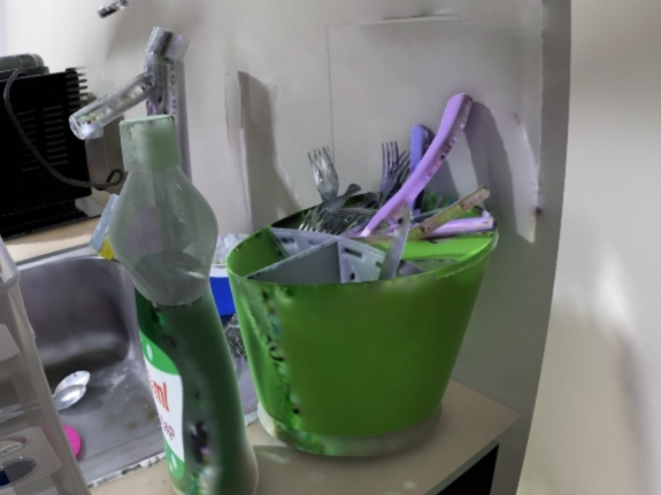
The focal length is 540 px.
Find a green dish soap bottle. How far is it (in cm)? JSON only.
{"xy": [192, 409], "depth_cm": 27.4}
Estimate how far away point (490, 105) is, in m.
0.359
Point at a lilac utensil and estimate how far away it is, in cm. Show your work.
Pixel: (459, 117)
Edges: (378, 234), (469, 95)
Size in pixels = sqrt((469 - 378)**2 + (234 - 95)**2) = 166 px
Actual size ~ 11.5 cm
Depth = focal length * actual size / size in pixels = 540 * 11.5 / 166 = 37.4 cm
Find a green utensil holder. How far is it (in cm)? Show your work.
Pixel: (370, 381)
Edges: (240, 329), (465, 331)
Size in pixels = sqrt((465 - 240)**2 + (331 - 329)**2) = 225 px
Actual size ~ 14.8 cm
Depth = focal length * actual size / size in pixels = 540 * 14.8 / 225 = 35.5 cm
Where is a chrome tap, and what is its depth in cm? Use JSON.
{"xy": [164, 80], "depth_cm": 55.2}
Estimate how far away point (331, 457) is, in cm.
36.4
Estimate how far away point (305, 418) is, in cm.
35.3
